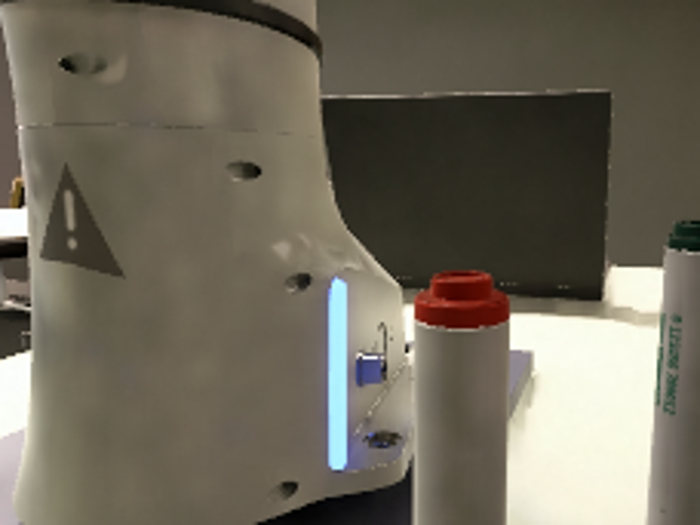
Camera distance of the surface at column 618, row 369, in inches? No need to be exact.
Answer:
16
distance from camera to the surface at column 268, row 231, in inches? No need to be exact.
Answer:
9
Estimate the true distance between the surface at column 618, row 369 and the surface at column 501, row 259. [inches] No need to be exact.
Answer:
10
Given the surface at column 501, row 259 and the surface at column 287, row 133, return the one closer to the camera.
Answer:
surface at column 287, row 133
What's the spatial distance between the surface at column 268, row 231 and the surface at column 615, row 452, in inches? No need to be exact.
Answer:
9
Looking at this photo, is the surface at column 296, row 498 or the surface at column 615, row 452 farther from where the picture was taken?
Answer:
surface at column 615, row 452
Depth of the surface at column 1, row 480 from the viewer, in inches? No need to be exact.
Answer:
12
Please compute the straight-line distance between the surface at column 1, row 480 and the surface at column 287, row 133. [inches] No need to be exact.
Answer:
8
